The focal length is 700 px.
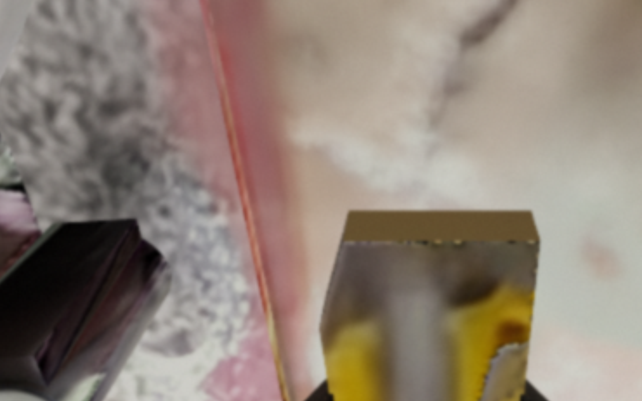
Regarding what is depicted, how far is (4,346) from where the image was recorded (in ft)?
0.643

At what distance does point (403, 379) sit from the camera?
12.6 cm

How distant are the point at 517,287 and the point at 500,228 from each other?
1.0cm

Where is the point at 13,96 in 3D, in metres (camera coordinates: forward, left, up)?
(0.245, 0.097, 0.032)

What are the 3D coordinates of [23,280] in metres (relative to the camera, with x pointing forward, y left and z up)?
(0.228, 0.090, -0.025)

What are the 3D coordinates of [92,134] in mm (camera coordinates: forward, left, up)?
(247, 74, 21)

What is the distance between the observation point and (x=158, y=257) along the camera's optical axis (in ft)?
0.861

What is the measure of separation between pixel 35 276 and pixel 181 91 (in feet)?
0.241

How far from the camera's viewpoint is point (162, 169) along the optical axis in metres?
0.250

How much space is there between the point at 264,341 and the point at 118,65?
0.114 meters

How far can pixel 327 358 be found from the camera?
0.412ft

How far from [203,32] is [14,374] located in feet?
0.369

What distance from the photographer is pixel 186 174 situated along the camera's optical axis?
0.250 meters

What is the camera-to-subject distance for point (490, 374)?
123 mm

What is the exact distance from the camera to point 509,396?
12.5 cm

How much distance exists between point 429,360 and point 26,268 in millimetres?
158

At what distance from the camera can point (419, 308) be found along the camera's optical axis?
0.388 ft
